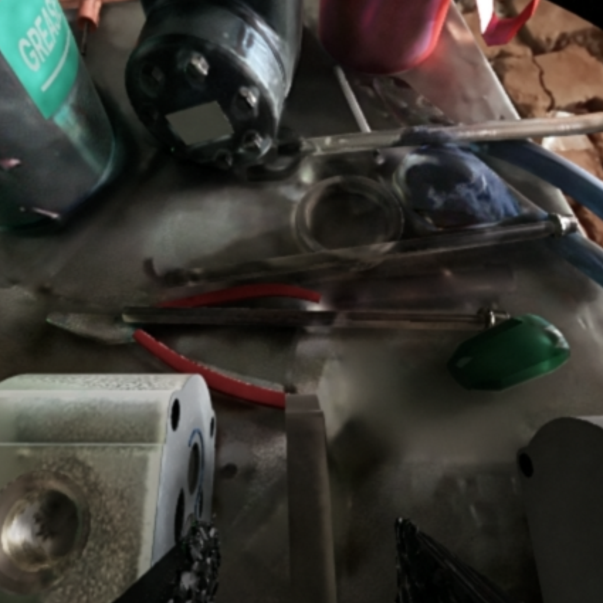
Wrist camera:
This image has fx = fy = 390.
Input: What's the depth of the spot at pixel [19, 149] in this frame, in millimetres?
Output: 189 millimeters
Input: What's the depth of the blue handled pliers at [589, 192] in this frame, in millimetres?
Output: 237 millimeters
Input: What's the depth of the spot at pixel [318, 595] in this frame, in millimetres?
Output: 100 millimeters
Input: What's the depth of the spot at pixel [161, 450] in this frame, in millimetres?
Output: 109 millimeters
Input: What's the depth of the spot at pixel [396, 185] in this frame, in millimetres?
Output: 244 millimeters
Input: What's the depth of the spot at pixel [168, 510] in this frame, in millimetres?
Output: 113 millimeters
